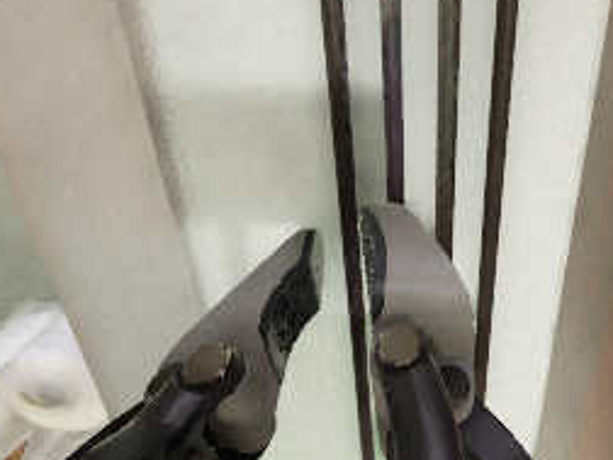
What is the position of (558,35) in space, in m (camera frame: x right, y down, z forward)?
(0.068, -0.052, 0.082)

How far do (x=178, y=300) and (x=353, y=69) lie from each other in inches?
3.79

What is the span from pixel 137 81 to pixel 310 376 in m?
0.119

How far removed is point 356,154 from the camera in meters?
0.115

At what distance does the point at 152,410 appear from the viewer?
0.252 feet

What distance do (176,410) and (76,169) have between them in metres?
0.063

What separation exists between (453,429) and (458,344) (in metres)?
0.022

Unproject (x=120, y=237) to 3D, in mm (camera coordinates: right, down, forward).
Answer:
(-45, 0, 123)

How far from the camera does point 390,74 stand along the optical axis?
3.73 inches

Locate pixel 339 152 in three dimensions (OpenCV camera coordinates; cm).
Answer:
(1.2, -2.3, 11.0)

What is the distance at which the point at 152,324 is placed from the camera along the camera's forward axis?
138 mm

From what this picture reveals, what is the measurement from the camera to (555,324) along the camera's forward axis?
12.5 cm

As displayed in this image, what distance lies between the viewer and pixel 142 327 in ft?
0.441

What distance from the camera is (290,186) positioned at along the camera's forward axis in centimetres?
12.6

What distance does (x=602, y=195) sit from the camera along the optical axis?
0.086 m

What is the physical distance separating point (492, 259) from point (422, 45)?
2.73 inches

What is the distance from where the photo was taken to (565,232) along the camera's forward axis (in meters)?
0.108
